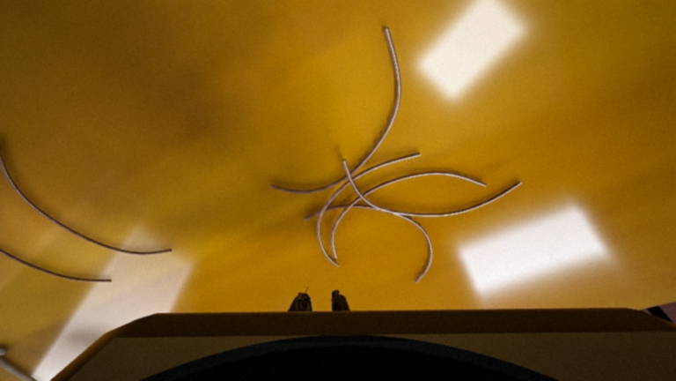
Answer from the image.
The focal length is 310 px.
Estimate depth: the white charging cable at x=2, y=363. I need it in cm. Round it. approx. 24 cm
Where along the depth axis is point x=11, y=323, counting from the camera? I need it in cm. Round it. approx. 21 cm
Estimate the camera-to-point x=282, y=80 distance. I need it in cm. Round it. approx. 11 cm
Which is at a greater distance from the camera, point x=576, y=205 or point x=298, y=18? point x=576, y=205
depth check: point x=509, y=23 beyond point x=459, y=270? no
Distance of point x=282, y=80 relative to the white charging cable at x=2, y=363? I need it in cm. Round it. approx. 33 cm
